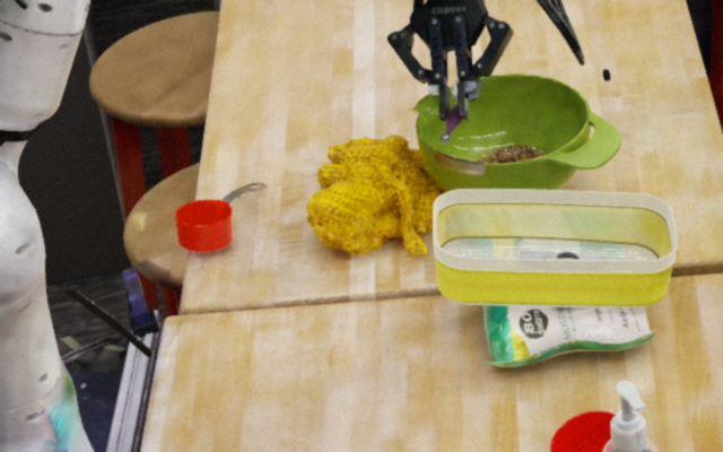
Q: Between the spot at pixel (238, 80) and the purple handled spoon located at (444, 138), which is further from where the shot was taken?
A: spot at pixel (238, 80)
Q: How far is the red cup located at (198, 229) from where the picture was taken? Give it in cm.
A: 226
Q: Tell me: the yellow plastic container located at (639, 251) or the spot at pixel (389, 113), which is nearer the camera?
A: yellow plastic container located at (639, 251)
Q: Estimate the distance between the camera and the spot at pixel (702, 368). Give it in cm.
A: 201
